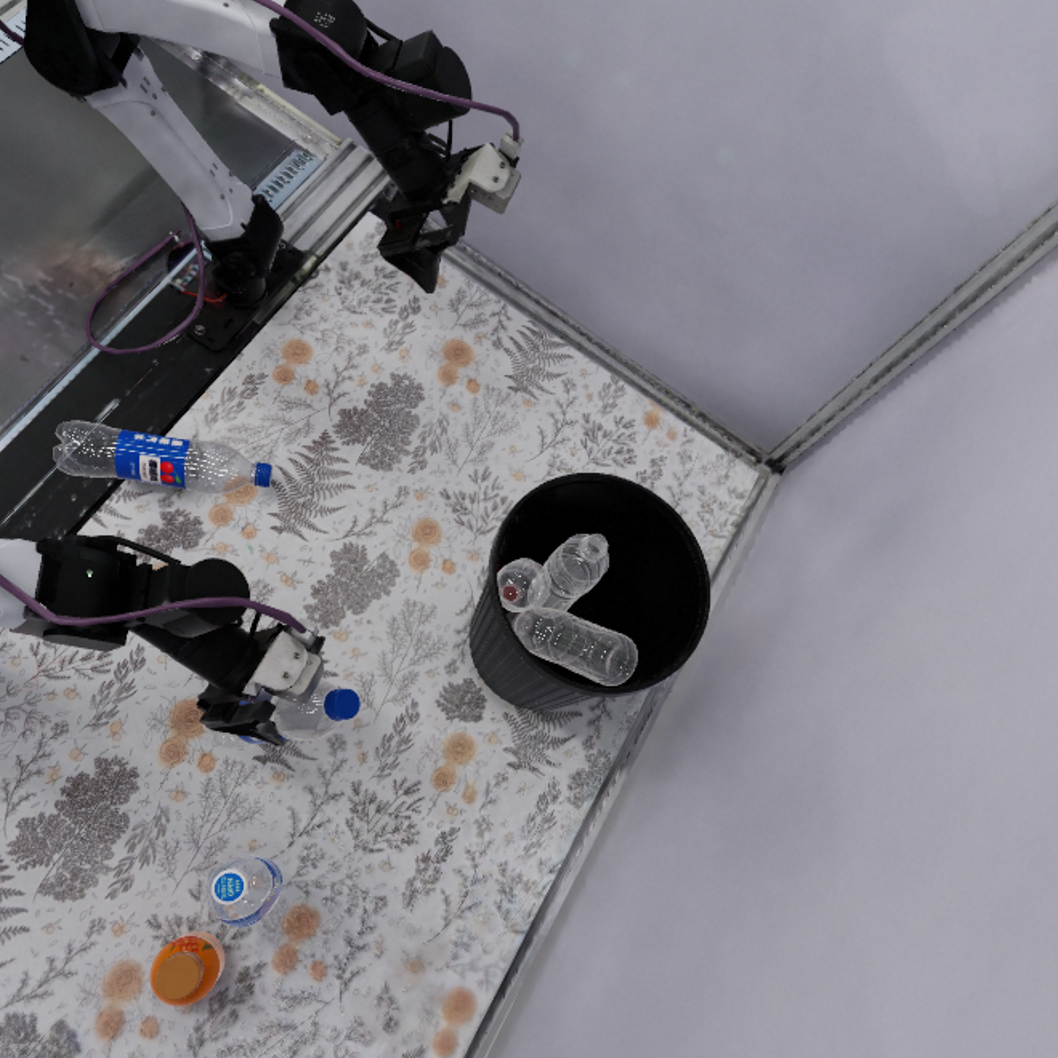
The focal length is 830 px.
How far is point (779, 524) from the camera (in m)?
1.209
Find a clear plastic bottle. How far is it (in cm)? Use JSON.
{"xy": [87, 452], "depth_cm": 95.8}
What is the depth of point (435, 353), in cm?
118.8
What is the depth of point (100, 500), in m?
1.012
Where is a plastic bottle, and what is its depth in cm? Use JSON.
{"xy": [593, 640], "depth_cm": 93.0}
